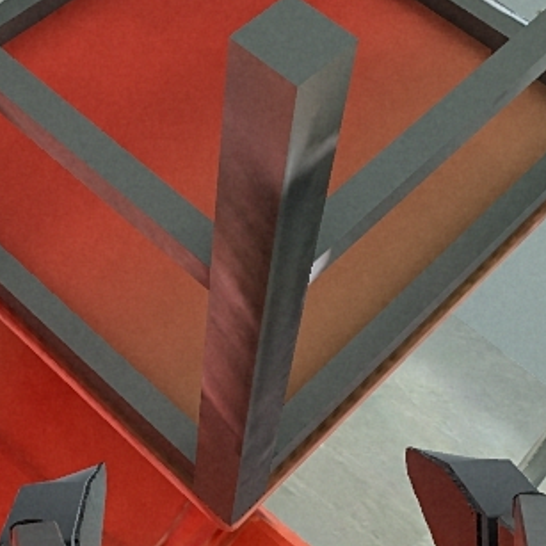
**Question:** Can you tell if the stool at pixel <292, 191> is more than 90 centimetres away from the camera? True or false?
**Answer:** false

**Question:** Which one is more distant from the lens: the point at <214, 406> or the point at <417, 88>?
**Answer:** the point at <417, 88>

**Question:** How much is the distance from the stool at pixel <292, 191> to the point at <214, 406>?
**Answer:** about 17 centimetres

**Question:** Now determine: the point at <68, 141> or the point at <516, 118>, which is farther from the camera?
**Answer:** the point at <516, 118>

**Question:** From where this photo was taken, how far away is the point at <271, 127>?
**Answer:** about 34 centimetres

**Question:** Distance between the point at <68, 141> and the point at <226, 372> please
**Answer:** about 11 centimetres

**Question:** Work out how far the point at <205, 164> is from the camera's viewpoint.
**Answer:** about 72 centimetres

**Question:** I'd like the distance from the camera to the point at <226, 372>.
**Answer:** about 48 centimetres

